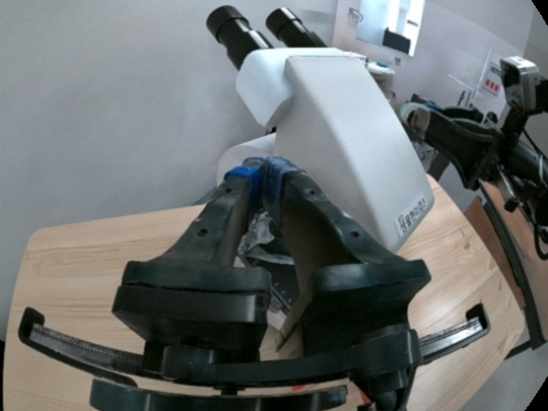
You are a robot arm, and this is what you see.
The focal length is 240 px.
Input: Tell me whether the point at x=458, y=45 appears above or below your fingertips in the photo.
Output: The point at x=458, y=45 appears above the fingertips in the photo.
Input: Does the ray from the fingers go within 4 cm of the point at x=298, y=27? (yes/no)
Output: No.
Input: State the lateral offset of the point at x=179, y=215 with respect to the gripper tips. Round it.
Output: Looks like 15 cm left.
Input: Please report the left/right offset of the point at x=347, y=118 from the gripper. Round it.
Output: 5 cm right or so.
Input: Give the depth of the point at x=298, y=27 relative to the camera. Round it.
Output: It's roughly 17 cm from the lens.
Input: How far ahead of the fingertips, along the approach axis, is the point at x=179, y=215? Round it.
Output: Something like 24 cm.
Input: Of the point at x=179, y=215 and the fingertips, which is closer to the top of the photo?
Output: The fingertips are nearer the top of the photo than the point at x=179, y=215.
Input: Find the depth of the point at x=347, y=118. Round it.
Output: Roughly 12 cm.
